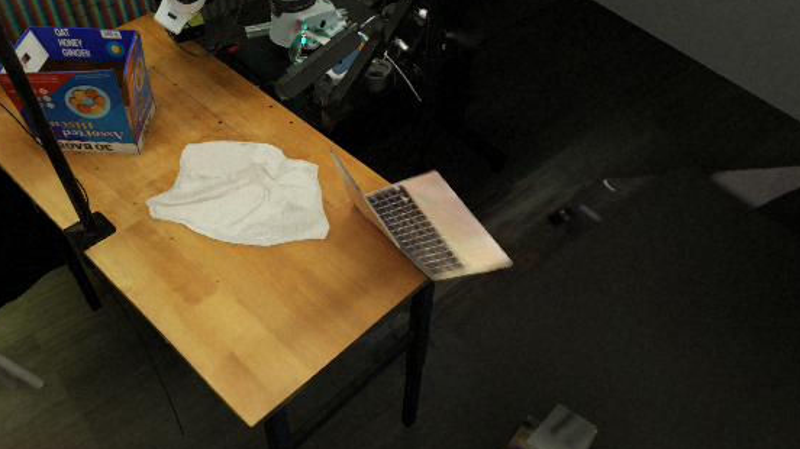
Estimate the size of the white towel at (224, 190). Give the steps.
Physical span ≈ 33.7 cm
Opposite edges: (172, 186), (321, 200)
Span in pixels = √((321 - 172)² + (200 - 186)²) = 150 px
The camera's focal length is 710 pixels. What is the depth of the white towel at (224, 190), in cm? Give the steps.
Depth = focal length · physical span / span in pixels = 710 · 33.7 / 150 = 159.5 cm
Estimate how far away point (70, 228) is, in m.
1.508
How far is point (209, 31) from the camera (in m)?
2.127
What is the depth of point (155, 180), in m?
1.615
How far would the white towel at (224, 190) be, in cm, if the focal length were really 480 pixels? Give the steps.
Depth = focal length · physical span / span in pixels = 480 · 33.7 / 150 = 107.8 cm
